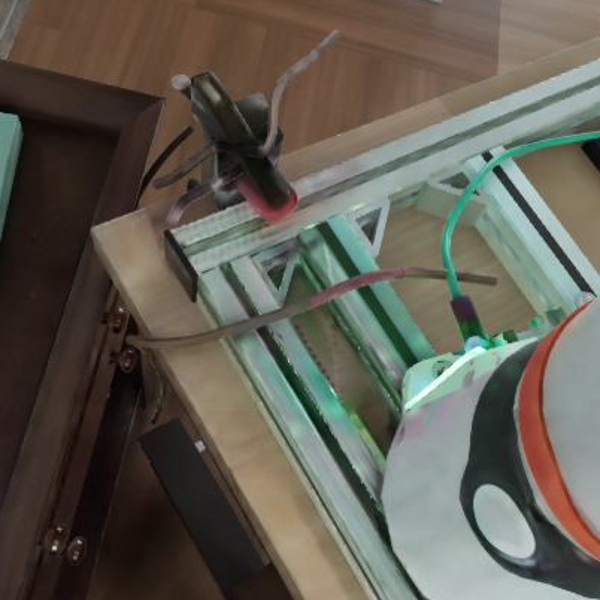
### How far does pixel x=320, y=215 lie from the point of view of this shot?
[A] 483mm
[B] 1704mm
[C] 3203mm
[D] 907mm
A

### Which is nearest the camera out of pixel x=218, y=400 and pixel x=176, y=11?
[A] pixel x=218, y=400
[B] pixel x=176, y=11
A

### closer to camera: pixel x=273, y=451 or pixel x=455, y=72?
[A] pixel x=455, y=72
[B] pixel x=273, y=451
B

